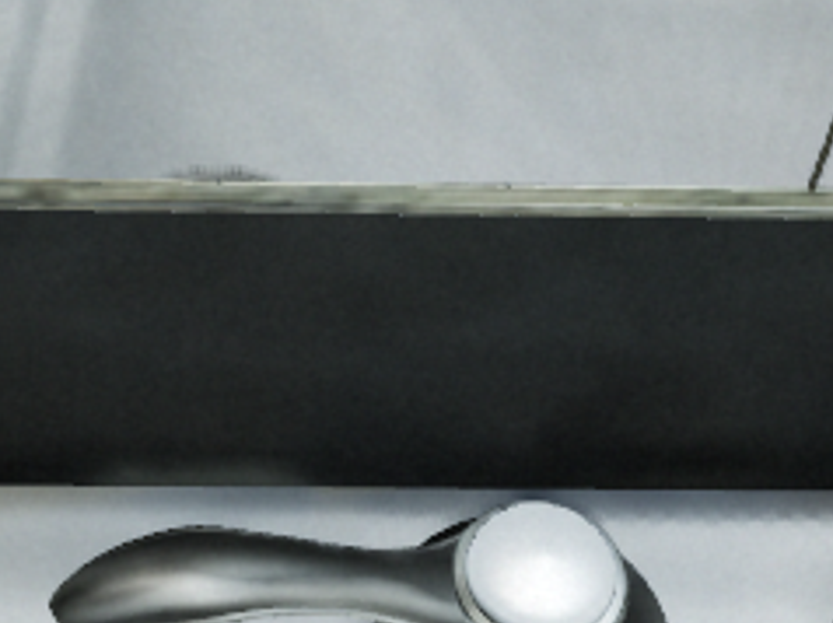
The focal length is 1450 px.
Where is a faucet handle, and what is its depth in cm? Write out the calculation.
Position in the image: (488, 600)
Edges: (56, 589), (630, 589)
Span in pixels = 630 − 56 = 574 px
Physical span ≈ 10.2 cm
Distance from the camera = focal length × physical span ÷ span in pixels = 1450 × 10.2 ÷ 574 = 25.8 cm
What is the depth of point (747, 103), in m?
0.22
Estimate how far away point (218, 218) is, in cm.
26.8
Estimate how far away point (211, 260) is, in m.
0.28
